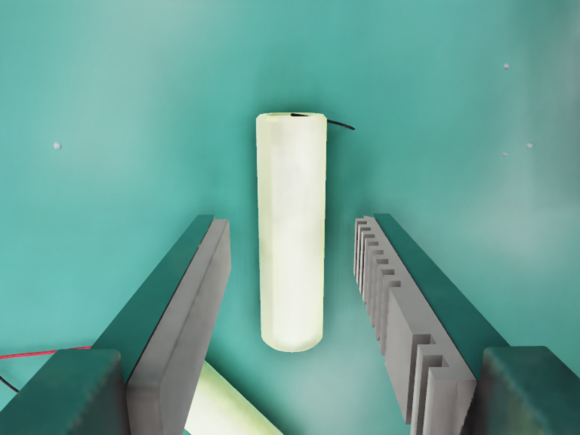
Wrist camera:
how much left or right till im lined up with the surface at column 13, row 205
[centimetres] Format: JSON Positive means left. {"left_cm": 6}
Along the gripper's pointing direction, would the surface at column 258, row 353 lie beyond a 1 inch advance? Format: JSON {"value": false}
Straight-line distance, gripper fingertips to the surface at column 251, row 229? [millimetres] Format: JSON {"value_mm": 16}
